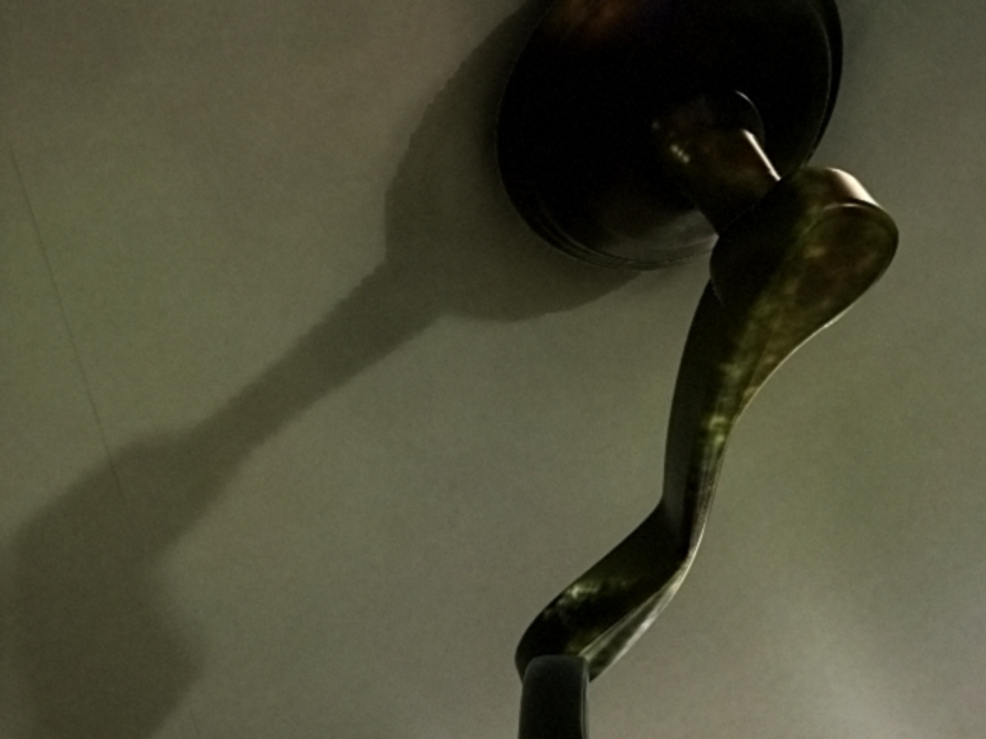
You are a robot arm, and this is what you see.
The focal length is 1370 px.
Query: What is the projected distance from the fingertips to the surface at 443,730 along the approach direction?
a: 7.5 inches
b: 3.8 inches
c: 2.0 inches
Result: a
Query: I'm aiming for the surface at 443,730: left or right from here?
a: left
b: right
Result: a
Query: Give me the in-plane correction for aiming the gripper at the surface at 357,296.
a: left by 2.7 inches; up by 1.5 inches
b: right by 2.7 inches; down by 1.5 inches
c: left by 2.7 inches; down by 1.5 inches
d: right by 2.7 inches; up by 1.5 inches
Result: a
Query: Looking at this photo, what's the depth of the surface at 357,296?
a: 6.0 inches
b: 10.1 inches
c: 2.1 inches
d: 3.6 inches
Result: b
